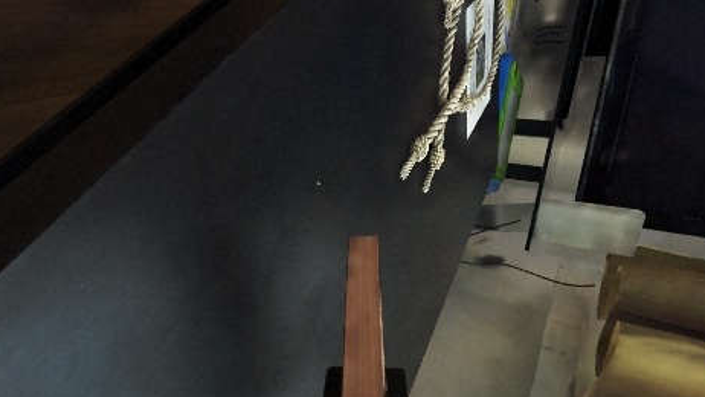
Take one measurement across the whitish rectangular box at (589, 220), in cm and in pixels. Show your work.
Real size ~ 10.6 cm
Edges: (584, 248), (593, 203)
Size in pixels = sqrt((593 - 584)**2 + (248 - 203)**2) = 46 px
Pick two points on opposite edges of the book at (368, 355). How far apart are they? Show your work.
Real size ~ 1.4 cm
Edges: (343, 355), (384, 355)
Size in pixels = 384 - 343 = 41 px
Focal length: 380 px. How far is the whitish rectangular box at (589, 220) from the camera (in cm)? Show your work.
Distance from the camera = focal length * real size / size in pixels = 380 * 10.6 / 46 = 87.6 cm
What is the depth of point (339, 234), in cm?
31.0
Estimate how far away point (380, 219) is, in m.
0.372
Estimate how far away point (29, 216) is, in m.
0.140
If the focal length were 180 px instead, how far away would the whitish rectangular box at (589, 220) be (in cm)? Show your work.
Distance from the camera = focal length * real size / size in pixels = 180 * 10.6 / 46 = 41.5 cm
